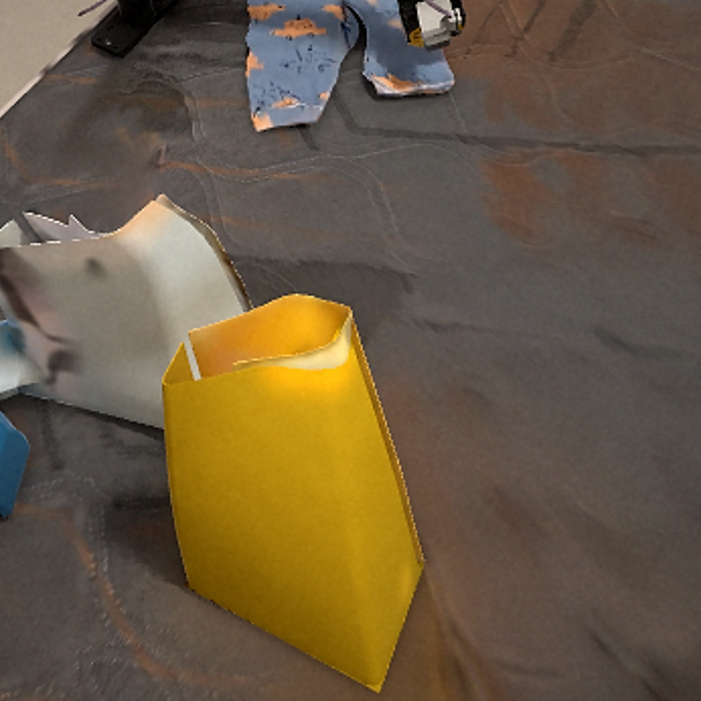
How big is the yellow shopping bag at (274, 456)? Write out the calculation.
Physical size ≈ 43.2 cm
Edge pixels: (239, 314), (327, 664)
Size in pixels = √((327 − 239)² + (664 − 314)²) = 361 px
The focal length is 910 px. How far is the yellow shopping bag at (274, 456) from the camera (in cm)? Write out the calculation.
Distance from the camera = focal length × physical size ÷ size in pixels = 910 × 43.2 ÷ 361 = 108.9 cm
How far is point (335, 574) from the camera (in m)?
1.05
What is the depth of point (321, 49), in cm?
162.1
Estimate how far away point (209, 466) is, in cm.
104.4
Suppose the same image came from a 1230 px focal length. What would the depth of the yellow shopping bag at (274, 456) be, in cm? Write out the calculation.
Distance from the camera = focal length × physical size ÷ size in pixels = 1230 × 43.2 ÷ 361 = 147.2 cm
